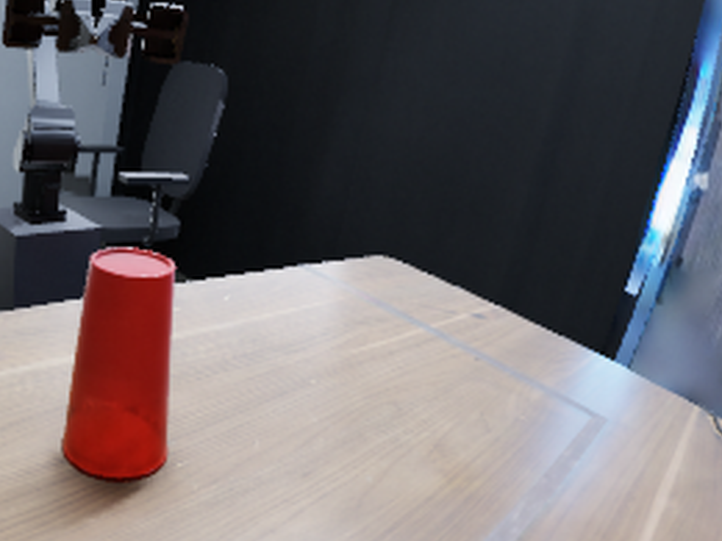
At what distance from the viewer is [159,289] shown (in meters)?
0.335

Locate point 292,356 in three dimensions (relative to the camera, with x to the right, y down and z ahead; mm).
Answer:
(-66, 84, 597)

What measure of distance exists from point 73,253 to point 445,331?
53.2cm

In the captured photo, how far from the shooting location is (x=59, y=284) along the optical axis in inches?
32.23

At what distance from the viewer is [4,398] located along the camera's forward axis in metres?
0.397

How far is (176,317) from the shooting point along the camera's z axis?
2.009 ft

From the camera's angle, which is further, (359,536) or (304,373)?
(304,373)

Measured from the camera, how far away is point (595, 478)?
0.517 metres

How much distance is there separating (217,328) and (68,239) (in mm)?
348

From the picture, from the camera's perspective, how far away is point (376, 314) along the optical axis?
768mm

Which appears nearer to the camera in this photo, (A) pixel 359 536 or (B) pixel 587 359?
(A) pixel 359 536

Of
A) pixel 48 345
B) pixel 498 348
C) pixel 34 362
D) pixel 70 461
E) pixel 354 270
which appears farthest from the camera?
pixel 354 270

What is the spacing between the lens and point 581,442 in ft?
1.895

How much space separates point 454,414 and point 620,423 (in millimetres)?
226

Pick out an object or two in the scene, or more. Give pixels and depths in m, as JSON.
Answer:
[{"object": "red cup", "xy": [104, 392], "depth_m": 0.335}]

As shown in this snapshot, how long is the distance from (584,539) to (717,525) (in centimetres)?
18.1

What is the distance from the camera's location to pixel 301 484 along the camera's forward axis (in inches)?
16.05

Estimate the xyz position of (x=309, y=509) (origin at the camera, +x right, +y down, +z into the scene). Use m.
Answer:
(-0.031, 0.156, 0.384)
